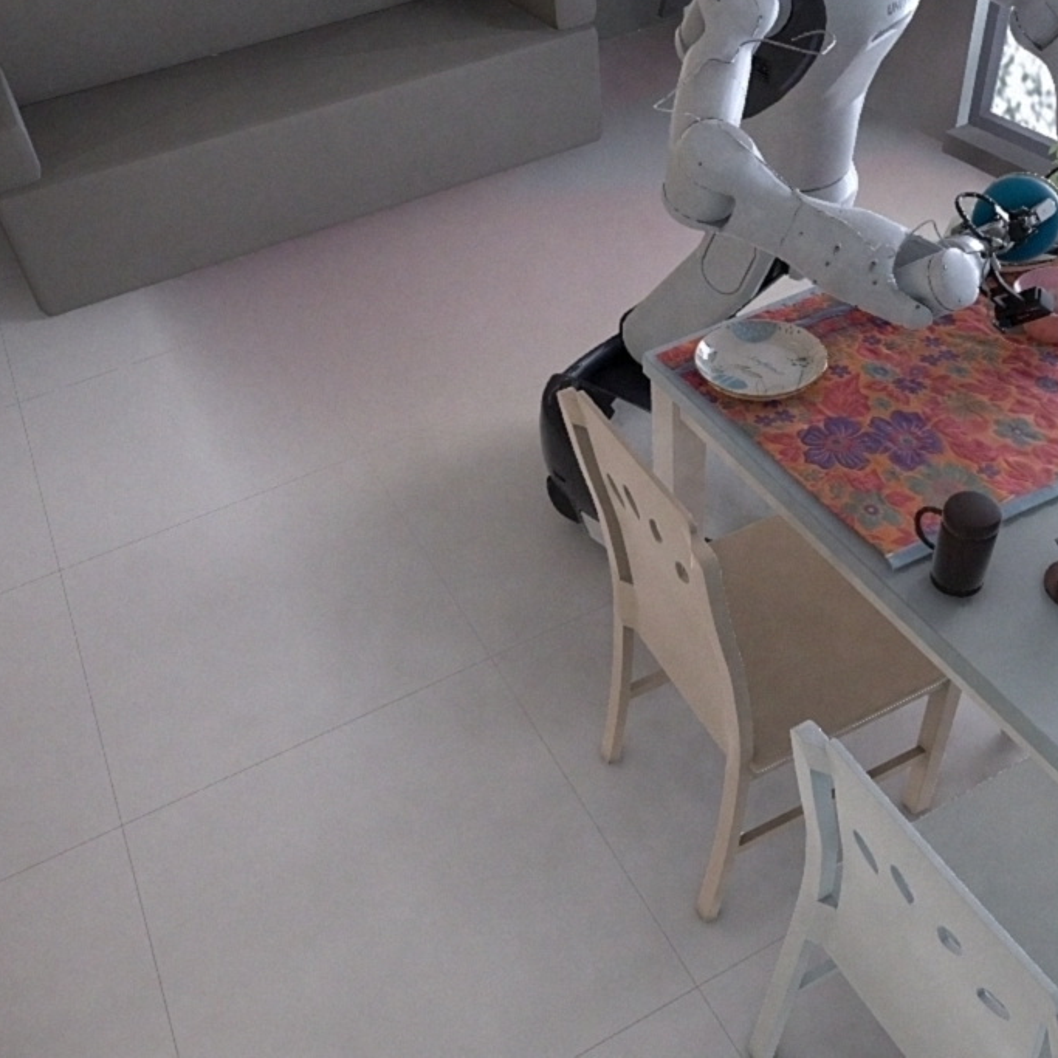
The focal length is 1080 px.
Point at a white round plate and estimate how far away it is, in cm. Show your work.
Location: (741, 350)
Opposite edges: (693, 360), (826, 360)
Size in pixels = 826 - 693 = 133 px
Actual size ≈ 20.3 cm
Depth = focal length * actual size / size in pixels = 1080 * 20.3 / 133 = 164.8 cm
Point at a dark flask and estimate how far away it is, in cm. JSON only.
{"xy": [948, 567], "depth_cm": 132.0}
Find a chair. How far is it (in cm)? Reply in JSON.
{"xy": [750, 671], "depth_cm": 167.1}
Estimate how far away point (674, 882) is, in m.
1.912
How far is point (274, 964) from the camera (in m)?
1.876
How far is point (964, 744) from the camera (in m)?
2.056
